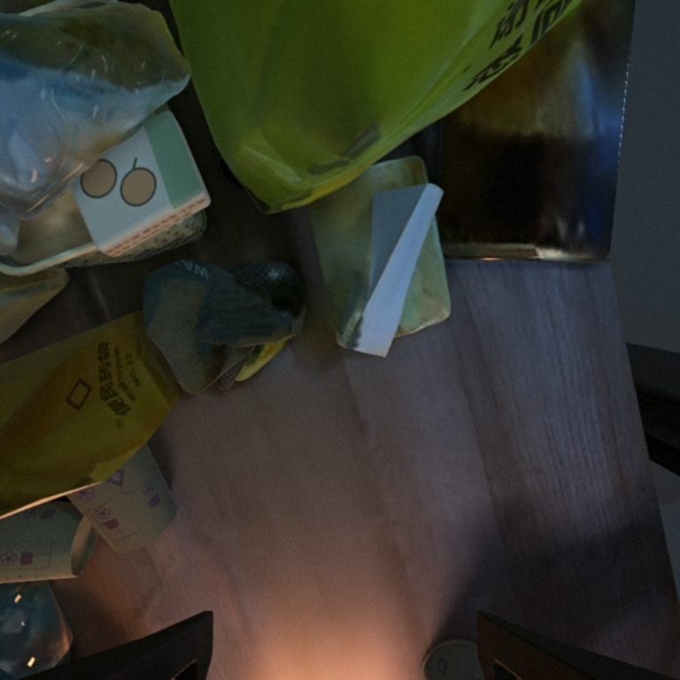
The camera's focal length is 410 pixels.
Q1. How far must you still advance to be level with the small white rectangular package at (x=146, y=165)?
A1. Something like 6.7cm.

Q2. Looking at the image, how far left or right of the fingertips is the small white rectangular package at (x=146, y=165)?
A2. Probably 9.9cm left.

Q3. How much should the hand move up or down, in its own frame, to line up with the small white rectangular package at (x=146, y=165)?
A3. You'd move 18.4cm up.

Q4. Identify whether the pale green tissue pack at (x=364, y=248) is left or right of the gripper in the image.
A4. Right.

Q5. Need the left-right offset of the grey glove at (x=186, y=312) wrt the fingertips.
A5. 11.4cm left, roughly.

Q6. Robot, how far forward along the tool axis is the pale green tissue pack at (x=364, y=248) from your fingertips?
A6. Looks like 16.2cm.

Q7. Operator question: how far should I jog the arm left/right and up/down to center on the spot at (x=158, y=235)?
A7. Approximately 11.9cm left and 16.7cm up.

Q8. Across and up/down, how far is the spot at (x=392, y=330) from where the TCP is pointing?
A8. About 3.7cm right and 10.7cm up.

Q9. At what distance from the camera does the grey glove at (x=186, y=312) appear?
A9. I'd say 30.0cm.

